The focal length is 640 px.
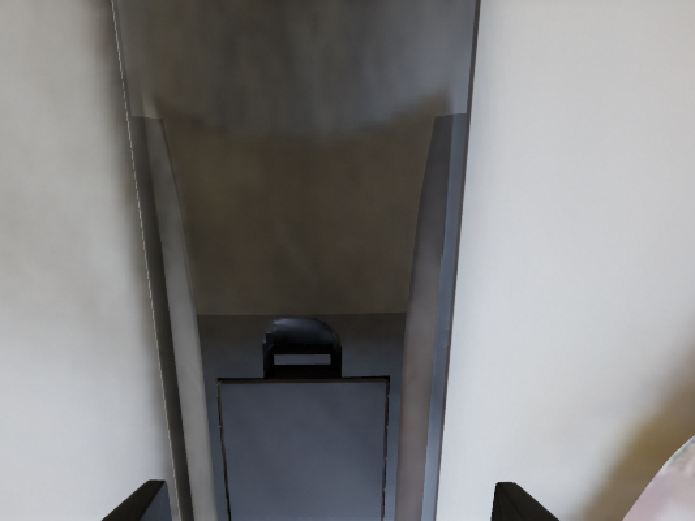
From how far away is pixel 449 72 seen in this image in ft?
0.28

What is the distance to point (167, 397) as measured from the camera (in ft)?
0.35

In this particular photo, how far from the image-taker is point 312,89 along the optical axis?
0.08m

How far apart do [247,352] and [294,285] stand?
0.038 ft

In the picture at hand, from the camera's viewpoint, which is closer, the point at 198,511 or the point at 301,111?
the point at 301,111

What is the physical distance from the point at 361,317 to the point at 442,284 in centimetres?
1.7

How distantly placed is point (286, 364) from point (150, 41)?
4.7 cm

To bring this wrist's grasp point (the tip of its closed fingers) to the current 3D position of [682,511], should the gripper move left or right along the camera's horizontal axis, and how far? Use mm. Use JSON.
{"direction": "right", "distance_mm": 67}

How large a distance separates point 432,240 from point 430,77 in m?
0.02

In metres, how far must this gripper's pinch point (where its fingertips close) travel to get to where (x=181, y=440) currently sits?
0.03

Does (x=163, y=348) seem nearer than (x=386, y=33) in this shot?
No

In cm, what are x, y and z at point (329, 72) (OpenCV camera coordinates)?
(-0.2, -2.4, 8.2)

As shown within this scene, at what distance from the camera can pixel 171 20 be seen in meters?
0.08

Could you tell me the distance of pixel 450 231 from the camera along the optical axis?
9.6 cm

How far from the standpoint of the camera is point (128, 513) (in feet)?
0.28

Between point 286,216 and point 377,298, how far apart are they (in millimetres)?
17

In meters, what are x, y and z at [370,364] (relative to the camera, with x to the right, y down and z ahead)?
(0.003, 0.015, 0.090)

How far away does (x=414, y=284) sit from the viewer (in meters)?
0.09

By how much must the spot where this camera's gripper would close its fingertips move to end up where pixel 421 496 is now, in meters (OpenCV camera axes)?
(0.016, 0.002, 0.012)

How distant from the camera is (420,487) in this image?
114 millimetres

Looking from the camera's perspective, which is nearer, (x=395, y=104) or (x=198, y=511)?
(x=395, y=104)

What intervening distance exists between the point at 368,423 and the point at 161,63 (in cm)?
5.8

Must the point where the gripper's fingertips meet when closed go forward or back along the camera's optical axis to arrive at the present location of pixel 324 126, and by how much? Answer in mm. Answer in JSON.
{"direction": "back", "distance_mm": 19}

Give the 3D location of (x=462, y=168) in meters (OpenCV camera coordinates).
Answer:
(0.016, -0.013, 0.093)

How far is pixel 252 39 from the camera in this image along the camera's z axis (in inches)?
3.17
